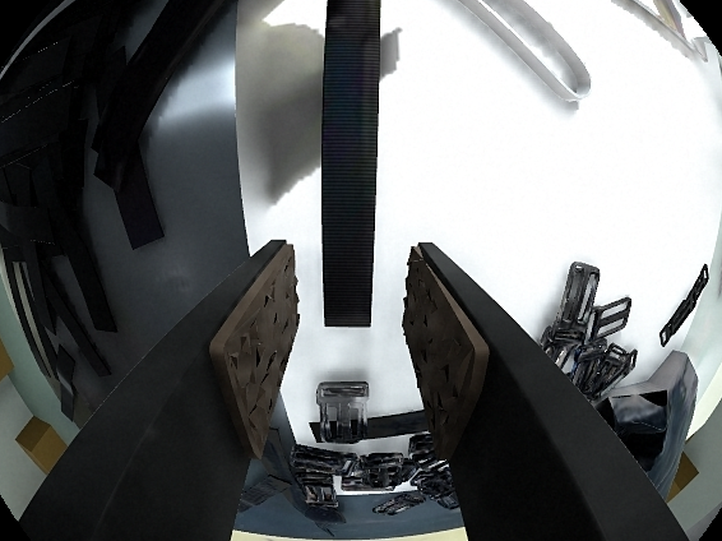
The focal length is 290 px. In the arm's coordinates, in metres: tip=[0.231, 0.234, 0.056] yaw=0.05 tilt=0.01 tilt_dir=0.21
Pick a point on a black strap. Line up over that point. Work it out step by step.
Black strap: at (36, 282)
Going straight down, the gripper lands at: (351, 263)
Offset right in the picture ≈ -0.174 m
Offset up in the picture ≈ -0.007 m
Picture right, in the arm's axes = (cos(yaw), sin(yaw)) = (cos(0.05), sin(0.05)) = (0.999, 0.050)
Picture up, in the arm's axes = (-sin(yaw), cos(yaw)) = (-0.050, 0.999)
Move = offset right × picture right + offset up × picture up = -0.174 × (0.999, 0.050) + (-0.007) × (-0.050, 0.999) = (-0.173, -0.016) m
Goal = tip + move = (0.231, 0.234) + (-0.173, -0.016) = (0.058, 0.218) m
Distance to move = √((-0.173)² + (-0.016)²) = 0.174 m
Lined up to begin with (within 0.02 m)? 0.174 ≥ 0.02, so no
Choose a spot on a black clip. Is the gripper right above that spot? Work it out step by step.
Black clip: at (591, 356)
Going straight down, the gripper lands at: (351, 263)
Offset right in the picture ≈ 0.123 m
Offset up in the picture ≈ -0.045 m
Picture right, in the arm's axes = (cos(yaw), sin(yaw)) = (cos(0.05), sin(0.05)) = (0.999, 0.050)
Picture up, in the arm's axes = (-sin(yaw), cos(yaw)) = (-0.050, 0.999)
Move = offset right × picture right + offset up × picture up = 0.123 × (0.999, 0.050) + (-0.045) × (-0.050, 0.999) = (0.125, -0.039) m
Goal = tip + move = (0.231, 0.234) + (0.125, -0.039) = (0.356, 0.195) m
Distance to move = √(0.125² + (-0.039)²) = 0.131 m
Lined up (within 0.02 m)? 0.131 ≥ 0.02, so no
